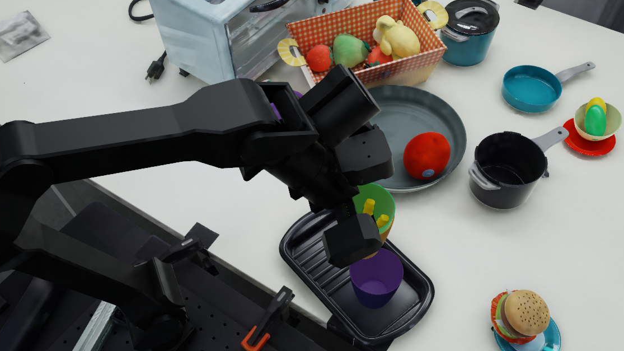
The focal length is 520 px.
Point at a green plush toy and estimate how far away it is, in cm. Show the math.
Location: (351, 53)
Endpoints: (333, 45), (365, 59)
Apparent size = √((365 − 333)² + (59 − 45)²) = 35 px
Actual size ≈ 6.9 cm
Depth = focal length × actual size ÷ apparent size = 520 × 6.9 ÷ 35 = 102.5 cm
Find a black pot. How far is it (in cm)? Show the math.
Location: (490, 172)
Endpoints: (483, 140), (541, 176)
Apparent size = √((541 − 483)² + (176 − 140)²) = 68 px
Actual size ≈ 11.4 cm
Depth = focal length × actual size ÷ apparent size = 520 × 11.4 ÷ 68 = 87.2 cm
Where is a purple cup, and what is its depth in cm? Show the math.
Location: (371, 279)
Endpoints: (354, 292), (402, 265)
Apparent size = √((402 − 354)² + (292 − 265)²) = 55 px
Actual size ≈ 8.0 cm
Depth = focal length × actual size ÷ apparent size = 520 × 8.0 ÷ 55 = 75.6 cm
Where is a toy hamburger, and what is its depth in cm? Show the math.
Location: (512, 314)
Endpoints: (496, 332), (541, 296)
Apparent size = √((541 − 496)² + (332 − 296)²) = 58 px
Actual size ≈ 8.0 cm
Depth = focal length × actual size ÷ apparent size = 520 × 8.0 ÷ 58 = 71.7 cm
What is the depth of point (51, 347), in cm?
76.5
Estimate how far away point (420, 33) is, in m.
1.041
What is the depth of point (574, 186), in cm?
93.3
